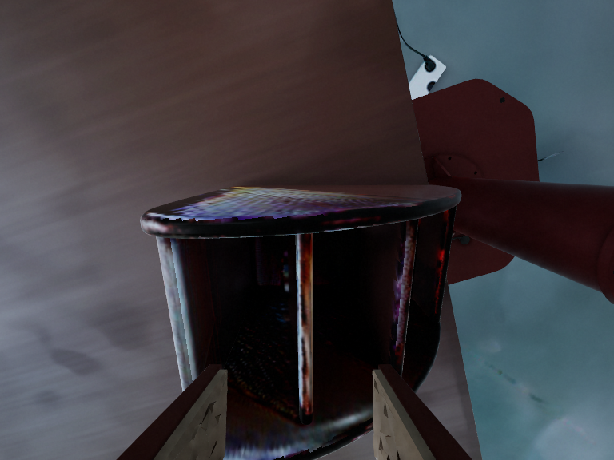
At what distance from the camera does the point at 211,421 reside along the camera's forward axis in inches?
2.15

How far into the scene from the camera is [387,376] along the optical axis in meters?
0.061

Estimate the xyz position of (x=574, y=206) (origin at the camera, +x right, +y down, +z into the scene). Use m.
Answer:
(0.332, -0.029, 0.299)

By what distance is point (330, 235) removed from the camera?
0.191 m

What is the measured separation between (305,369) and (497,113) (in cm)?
83.0

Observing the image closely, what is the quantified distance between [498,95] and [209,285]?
84.2 cm

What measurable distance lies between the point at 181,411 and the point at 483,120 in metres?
0.844

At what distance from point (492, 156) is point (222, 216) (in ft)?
2.728

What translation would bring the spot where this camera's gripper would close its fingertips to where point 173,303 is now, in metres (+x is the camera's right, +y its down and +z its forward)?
(-0.046, -0.024, 0.019)

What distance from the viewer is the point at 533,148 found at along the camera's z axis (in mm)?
663

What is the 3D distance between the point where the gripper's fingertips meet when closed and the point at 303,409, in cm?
4.3

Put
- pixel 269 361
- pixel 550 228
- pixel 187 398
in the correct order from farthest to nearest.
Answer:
1. pixel 550 228
2. pixel 269 361
3. pixel 187 398

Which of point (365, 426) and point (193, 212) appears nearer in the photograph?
point (193, 212)

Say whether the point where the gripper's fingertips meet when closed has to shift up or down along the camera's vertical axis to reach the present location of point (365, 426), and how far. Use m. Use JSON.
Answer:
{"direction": "down", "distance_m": 0.035}

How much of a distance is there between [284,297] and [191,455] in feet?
0.524

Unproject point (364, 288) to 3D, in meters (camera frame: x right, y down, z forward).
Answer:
(0.043, 0.043, 0.178)

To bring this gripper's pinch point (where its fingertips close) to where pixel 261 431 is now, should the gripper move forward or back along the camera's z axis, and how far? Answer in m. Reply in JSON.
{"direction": "forward", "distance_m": 0.035}

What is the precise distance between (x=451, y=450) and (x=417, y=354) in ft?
0.390

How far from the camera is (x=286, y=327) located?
168 millimetres

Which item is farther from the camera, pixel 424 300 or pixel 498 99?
pixel 498 99

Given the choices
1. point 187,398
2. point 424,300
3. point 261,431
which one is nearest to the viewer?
point 187,398

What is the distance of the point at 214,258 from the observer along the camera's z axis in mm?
120

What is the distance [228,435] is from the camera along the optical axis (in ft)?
0.327

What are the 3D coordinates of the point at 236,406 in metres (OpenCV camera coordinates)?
(-0.033, 0.082, 0.112)

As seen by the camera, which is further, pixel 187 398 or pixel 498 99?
pixel 498 99

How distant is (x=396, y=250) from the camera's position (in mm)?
115

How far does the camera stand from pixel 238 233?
0.222 feet
